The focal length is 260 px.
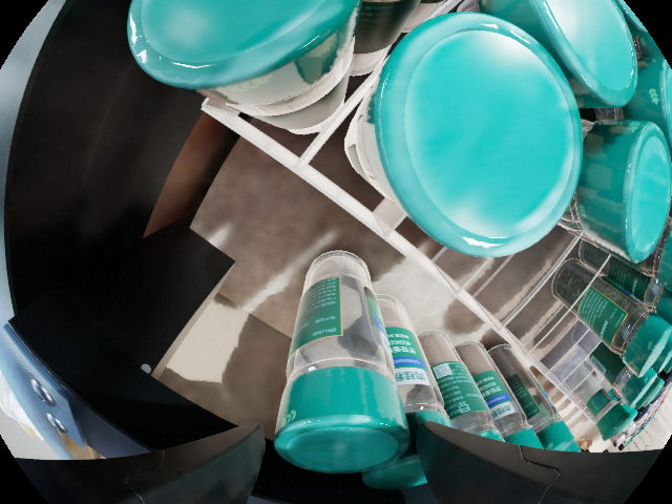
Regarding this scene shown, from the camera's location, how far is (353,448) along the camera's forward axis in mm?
62

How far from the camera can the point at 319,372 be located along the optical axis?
72 mm

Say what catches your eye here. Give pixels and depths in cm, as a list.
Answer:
- green topped spice jar [366,416]: 5.7 cm
- green topped seasoning bottle [597,394]: 16.1 cm

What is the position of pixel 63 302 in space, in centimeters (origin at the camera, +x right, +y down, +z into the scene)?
(-9.7, 1.8, 5.6)

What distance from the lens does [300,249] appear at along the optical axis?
16.6cm

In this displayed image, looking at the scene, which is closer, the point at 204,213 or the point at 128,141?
the point at 128,141

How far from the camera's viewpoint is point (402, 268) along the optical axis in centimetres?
17.1

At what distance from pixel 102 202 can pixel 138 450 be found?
0.298ft

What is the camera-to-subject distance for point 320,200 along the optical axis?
15.4cm

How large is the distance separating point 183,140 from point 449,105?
4.67 inches

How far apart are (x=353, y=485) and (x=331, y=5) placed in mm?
138

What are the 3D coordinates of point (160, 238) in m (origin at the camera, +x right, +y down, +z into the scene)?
(-0.102, -0.008, 0.130)

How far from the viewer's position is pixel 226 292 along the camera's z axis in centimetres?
17.8

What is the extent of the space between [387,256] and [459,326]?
0.090 meters

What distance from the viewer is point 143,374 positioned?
0.065 m

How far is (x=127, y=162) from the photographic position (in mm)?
74

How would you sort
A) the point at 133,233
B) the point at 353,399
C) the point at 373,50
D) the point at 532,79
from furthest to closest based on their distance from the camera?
the point at 133,233, the point at 373,50, the point at 353,399, the point at 532,79

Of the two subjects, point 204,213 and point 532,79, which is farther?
point 204,213
